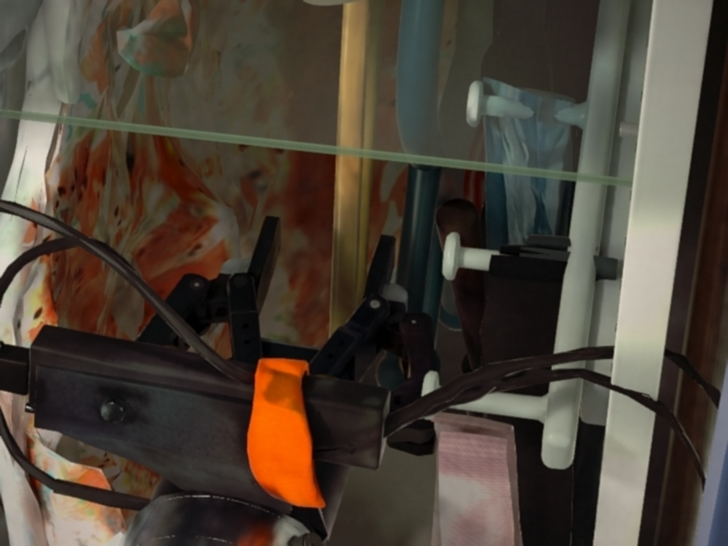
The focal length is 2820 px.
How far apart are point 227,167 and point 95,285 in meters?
0.332

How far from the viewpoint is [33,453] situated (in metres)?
1.414

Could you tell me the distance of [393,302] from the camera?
1.234 m

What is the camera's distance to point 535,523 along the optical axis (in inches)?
54.18

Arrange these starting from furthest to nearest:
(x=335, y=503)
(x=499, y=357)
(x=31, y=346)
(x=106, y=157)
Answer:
(x=106, y=157) > (x=499, y=357) > (x=335, y=503) > (x=31, y=346)

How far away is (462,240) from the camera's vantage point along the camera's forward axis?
1514 mm

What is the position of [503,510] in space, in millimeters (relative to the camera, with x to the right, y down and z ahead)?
(60, 102, 1209)

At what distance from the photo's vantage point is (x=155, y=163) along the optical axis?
1472 mm

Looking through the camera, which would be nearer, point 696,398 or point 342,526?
point 696,398

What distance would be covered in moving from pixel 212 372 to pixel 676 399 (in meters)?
1.086

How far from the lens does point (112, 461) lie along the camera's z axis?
4.919 ft

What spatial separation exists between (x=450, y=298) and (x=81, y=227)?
0.378m

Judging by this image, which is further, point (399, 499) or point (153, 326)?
point (399, 499)

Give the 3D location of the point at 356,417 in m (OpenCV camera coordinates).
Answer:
(-0.003, 0.055, 1.078)

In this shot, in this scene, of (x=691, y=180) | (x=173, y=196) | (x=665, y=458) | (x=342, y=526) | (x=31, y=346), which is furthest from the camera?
(x=665, y=458)

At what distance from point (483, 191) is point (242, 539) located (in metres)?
0.618

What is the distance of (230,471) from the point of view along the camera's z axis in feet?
3.616

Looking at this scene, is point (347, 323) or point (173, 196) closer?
point (347, 323)

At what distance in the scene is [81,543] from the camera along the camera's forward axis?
1421 mm

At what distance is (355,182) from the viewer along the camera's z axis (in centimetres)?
130.9

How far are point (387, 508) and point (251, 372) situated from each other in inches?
39.68

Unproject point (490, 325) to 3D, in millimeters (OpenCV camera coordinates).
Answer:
(55, 23, 1222)
